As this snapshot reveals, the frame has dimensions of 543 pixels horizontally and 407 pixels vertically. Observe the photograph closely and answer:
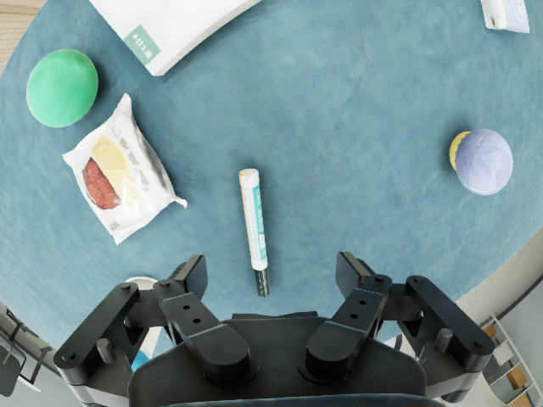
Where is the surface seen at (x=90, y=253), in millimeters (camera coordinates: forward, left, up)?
(232, 222, -62)

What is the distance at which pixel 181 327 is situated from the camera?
0.06 m

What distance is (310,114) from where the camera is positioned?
0.18 m

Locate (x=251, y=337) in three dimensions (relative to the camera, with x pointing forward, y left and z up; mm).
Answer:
(67, 6, -42)

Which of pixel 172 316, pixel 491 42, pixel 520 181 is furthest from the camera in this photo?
pixel 520 181

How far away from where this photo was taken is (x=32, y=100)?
9.5 cm

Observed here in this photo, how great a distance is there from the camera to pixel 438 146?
0.20 meters

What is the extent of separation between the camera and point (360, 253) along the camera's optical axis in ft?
0.83

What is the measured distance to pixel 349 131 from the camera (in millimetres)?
188

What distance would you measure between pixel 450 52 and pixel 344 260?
0.718 feet

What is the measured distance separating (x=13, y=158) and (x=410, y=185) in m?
0.45

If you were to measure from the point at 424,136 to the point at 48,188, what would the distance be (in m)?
0.40

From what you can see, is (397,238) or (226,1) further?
(397,238)

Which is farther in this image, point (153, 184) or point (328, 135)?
point (328, 135)

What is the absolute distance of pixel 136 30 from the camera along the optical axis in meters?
0.12

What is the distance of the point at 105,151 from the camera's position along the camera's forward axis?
15.4 cm

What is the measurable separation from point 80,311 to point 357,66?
512mm
